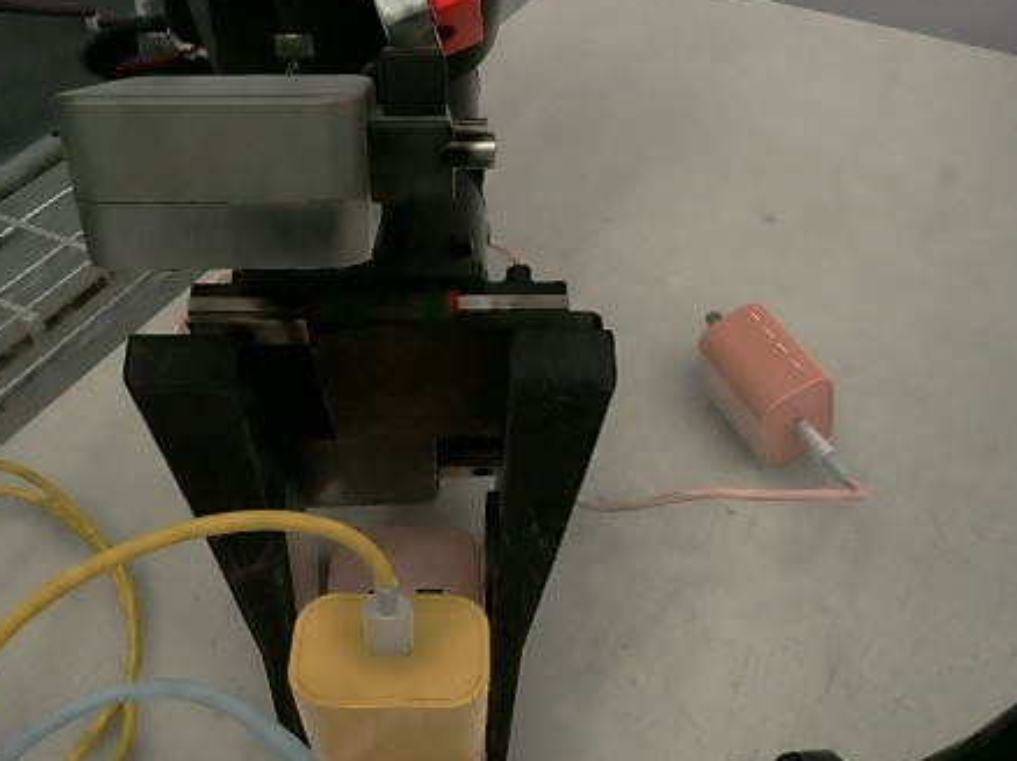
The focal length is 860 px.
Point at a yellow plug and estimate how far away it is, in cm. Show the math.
Position in the image: (344, 727)
Edge pixels: (290, 686), (487, 686)
Size in pixels = 487 - 290 = 197 px
Actual size ~ 4.1 cm
Depth = focal length * actual size / size in pixels = 860 * 4.1 / 197 = 17.9 cm
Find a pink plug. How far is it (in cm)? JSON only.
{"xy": [762, 353], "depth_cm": 29.2}
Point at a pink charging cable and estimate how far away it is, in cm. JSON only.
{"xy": [853, 495], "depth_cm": 25.3}
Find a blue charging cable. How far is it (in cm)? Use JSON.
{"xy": [112, 697], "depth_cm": 14.9}
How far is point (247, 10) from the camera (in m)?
0.244
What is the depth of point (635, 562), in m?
0.288
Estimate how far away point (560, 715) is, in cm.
25.3
